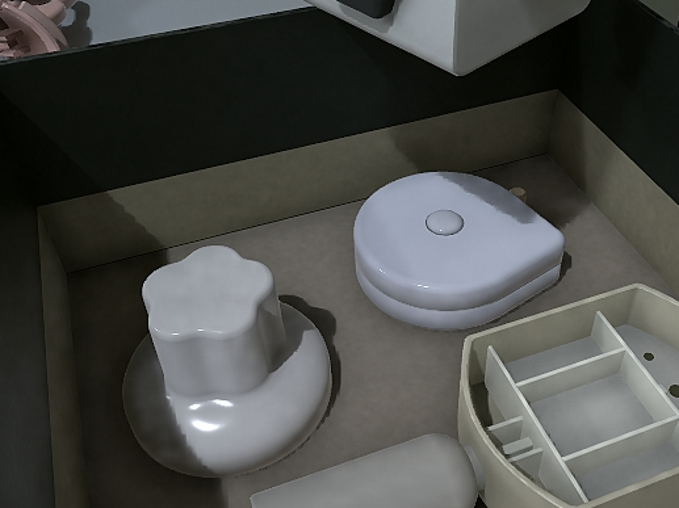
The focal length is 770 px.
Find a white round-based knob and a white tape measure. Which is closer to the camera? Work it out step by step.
White round-based knob: at (187, 381), depth ≈ 16.7 cm
White tape measure: at (432, 281), depth ≈ 19.6 cm
Compare the depths: 16.7 < 19.6
Closer to the camera: white round-based knob
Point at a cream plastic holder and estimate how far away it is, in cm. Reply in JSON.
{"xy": [570, 394], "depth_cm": 17.5}
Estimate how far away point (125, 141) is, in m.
0.203
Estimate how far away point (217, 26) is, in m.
0.193
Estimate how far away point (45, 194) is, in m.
0.205
